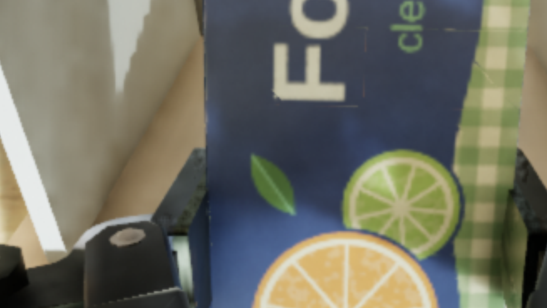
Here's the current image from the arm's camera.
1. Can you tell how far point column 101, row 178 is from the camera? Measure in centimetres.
30.0
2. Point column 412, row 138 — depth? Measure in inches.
4.4
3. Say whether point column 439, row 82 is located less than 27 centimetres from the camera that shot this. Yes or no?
yes
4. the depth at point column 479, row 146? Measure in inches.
4.3
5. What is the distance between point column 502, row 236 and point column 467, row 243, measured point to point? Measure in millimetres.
7
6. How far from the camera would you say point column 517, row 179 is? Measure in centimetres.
11.4
